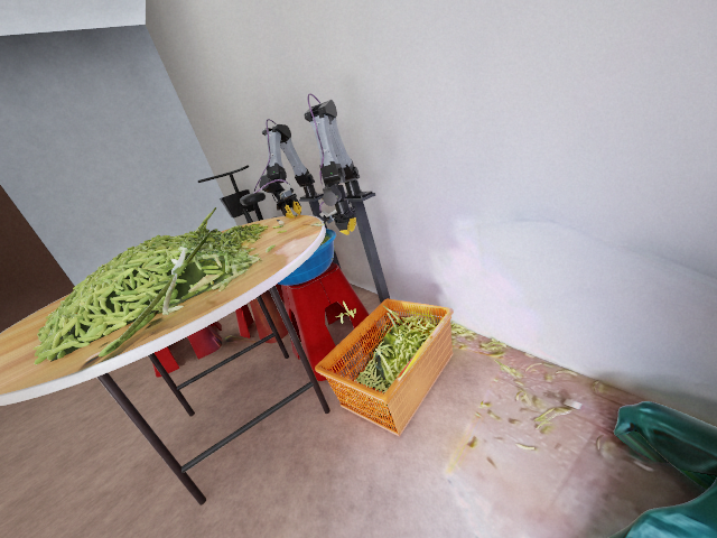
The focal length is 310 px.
In this picture, how far from the camera is the surface at (337,167) (feet)? No need to be exact. Leave out the unit. 4
From the surface at (96,322), how far is the orange crate at pixel (402,405) (feet)? No need to be exact. Leave out the unit. 3
Report the depth value at the orange crate at pixel (402,405). In feet, please. No need to be exact. Leave out the unit. 4
